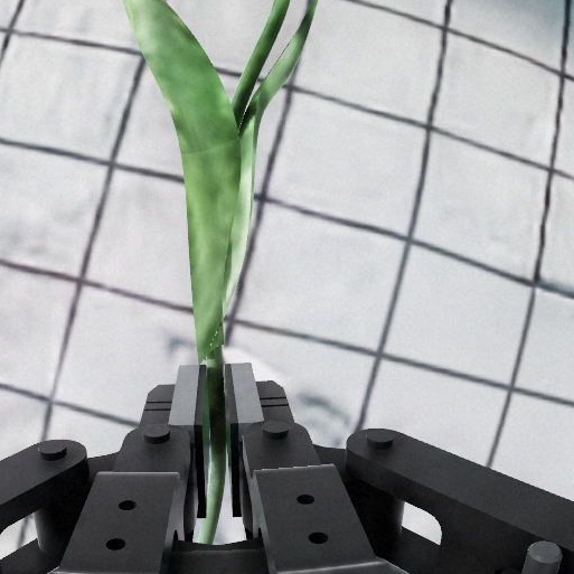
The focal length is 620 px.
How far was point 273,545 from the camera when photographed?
7.1 cm

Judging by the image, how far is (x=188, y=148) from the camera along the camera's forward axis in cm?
13.3

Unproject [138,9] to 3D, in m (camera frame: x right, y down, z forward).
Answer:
(-0.033, -0.065, 0.132)

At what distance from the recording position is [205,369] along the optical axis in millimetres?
145

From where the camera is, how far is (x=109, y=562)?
6.6cm

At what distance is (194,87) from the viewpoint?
0.449 feet

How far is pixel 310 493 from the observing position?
0.08 m

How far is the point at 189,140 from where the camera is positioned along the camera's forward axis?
135 millimetres

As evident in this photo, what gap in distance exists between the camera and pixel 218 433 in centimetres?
15.3

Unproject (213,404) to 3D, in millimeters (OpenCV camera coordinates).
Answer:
(-18, 29, 152)

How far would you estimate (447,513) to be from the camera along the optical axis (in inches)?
3.54

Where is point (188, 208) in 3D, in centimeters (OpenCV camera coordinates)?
(-2.1, -1.7, 13.2)
